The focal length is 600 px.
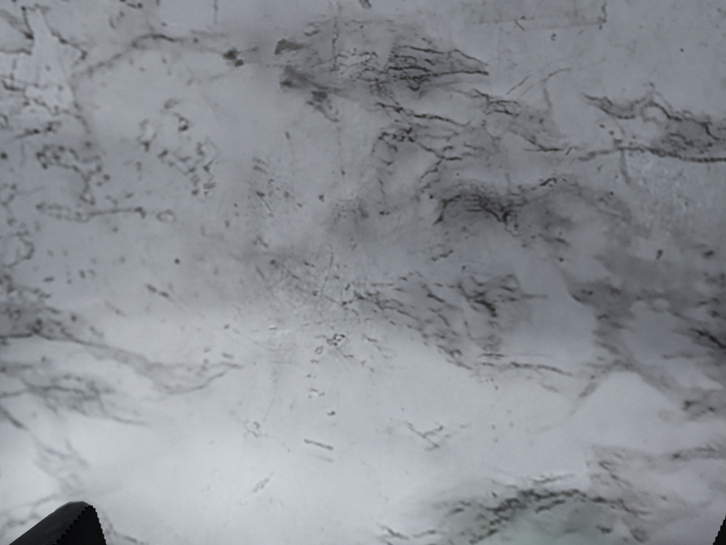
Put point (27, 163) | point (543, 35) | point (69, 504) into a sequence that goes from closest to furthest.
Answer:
point (69, 504) → point (27, 163) → point (543, 35)

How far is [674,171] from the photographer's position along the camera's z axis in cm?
24.8

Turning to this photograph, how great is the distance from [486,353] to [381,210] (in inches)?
2.80

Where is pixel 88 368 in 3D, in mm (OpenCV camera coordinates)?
(-103, 36, 224)

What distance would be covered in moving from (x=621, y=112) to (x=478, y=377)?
12.1 centimetres

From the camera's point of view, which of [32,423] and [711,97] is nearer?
[32,423]

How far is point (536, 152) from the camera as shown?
241 mm

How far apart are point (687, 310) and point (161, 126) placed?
8.74 inches

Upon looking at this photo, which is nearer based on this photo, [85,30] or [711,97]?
[85,30]

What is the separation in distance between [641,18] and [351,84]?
0.12 metres

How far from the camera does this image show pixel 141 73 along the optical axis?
0.732 feet

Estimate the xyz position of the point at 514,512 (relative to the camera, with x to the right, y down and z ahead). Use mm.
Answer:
(62, 98, 245)

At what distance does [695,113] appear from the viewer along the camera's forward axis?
0.816 ft

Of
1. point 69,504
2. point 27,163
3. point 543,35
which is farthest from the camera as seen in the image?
point 543,35

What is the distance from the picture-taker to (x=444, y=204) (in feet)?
0.78

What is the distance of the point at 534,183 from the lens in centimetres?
24.2

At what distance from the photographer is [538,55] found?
0.24 meters

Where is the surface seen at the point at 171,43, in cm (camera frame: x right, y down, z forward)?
(-7.1, -8.5, 22.4)

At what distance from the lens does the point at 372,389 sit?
0.24 m

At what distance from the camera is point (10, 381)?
22.1cm

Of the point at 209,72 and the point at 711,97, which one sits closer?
the point at 209,72

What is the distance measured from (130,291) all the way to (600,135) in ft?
0.64

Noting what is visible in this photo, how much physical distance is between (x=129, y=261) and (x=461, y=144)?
0.443 ft
